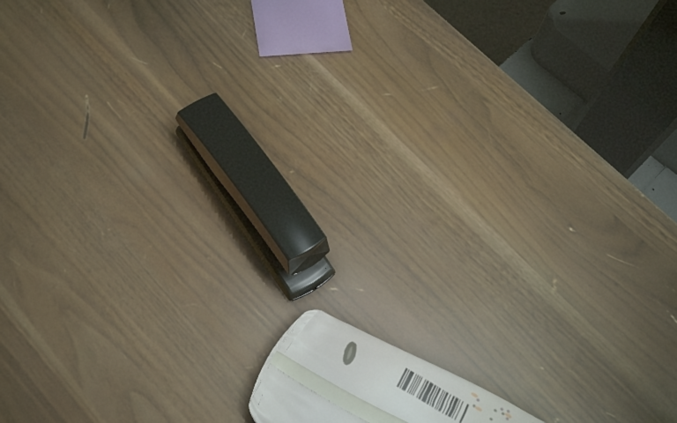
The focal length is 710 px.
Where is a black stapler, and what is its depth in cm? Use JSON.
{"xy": [244, 183], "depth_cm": 45.3}
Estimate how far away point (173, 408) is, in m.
0.447
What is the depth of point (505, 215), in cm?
51.5
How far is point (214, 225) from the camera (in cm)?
49.9
